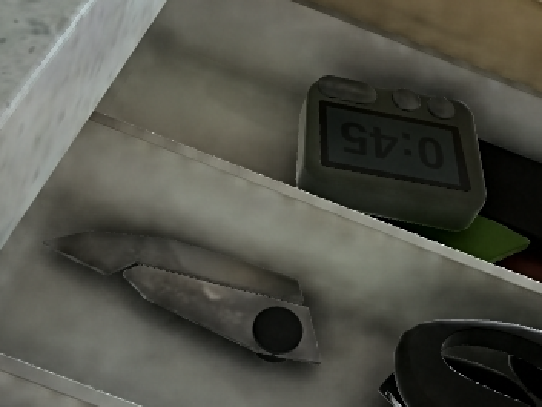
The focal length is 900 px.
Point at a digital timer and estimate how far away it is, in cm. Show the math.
Position in the image: (429, 135)
Edge pixels: (299, 133), (481, 170)
Apparent span = √((481 − 299)² + (170 − 133)²) = 186 px
Physical span ≈ 7.2 cm
Distance from the camera = focal length × physical span / apparent span = 900 × 7.2 / 186 = 34.8 cm
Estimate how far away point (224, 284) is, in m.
0.328
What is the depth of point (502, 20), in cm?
35.6
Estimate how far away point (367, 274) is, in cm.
32.6
